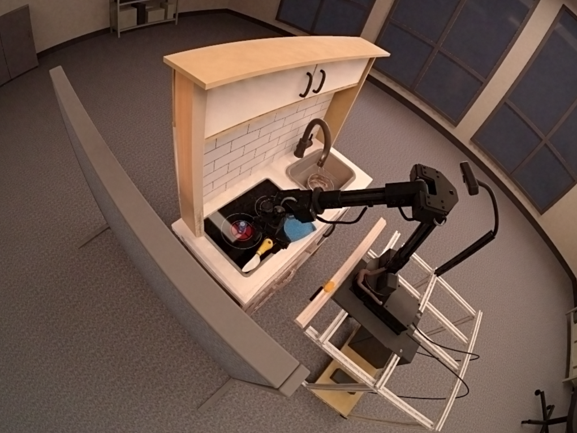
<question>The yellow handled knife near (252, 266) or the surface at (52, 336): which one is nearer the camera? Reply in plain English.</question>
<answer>That would be the yellow handled knife near (252, 266).</answer>
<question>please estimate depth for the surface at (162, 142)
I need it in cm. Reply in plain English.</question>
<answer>Depth: 163.1 cm.</answer>
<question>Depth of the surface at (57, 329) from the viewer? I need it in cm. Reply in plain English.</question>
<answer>About 81.1 cm from the camera.</answer>
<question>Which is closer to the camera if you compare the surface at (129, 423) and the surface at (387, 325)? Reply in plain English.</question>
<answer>The surface at (387, 325), by the look of it.</answer>
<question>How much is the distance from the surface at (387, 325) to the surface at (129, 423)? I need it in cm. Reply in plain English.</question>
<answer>Around 111.0 cm.</answer>
